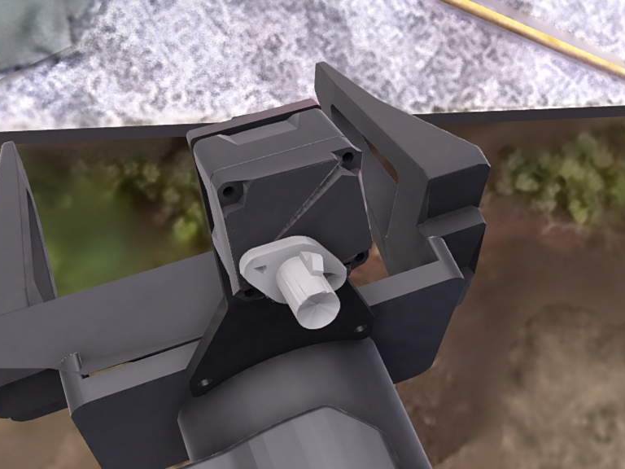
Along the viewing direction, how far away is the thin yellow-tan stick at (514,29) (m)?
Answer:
approx. 0.443 metres
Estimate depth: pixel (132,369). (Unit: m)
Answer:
approx. 0.198 metres
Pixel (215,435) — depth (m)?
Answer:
approx. 0.205 metres
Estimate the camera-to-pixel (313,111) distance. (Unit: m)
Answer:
approx. 0.155 metres
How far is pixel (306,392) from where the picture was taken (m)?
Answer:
approx. 0.201 metres
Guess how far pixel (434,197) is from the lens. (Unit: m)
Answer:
approx. 0.238 metres
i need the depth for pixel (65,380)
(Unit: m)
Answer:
approx. 0.199 metres
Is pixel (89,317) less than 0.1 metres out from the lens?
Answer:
no
